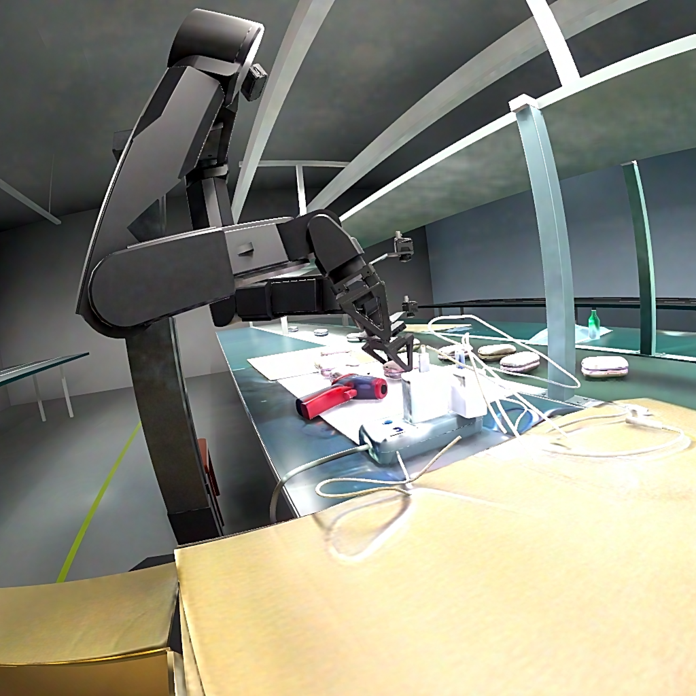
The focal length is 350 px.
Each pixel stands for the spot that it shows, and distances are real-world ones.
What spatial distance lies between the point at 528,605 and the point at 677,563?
0.105 meters

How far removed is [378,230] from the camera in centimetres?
146.4

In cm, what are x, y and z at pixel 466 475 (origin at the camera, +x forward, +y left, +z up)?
(28.9, -10.6, -11.4)

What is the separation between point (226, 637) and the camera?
129 millimetres

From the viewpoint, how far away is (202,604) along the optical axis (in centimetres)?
15.2

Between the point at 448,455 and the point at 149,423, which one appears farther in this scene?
the point at 149,423

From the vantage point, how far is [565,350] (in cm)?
45.9

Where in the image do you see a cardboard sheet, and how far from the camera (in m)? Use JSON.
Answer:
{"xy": [300, 359], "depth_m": 1.154}

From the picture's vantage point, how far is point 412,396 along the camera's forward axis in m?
0.386

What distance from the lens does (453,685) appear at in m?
0.095

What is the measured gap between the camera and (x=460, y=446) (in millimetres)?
390

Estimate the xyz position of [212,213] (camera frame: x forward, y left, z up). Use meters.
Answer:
(0.694, 0.296, 0.293)

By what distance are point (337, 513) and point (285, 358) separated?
99.8 cm

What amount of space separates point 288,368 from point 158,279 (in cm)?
71.1

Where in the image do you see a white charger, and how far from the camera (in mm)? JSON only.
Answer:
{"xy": [418, 404], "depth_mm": 388}

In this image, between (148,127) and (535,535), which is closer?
(535,535)

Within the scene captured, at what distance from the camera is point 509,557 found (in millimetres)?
173

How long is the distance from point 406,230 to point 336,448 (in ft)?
4.192

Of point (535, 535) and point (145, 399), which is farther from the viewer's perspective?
point (145, 399)
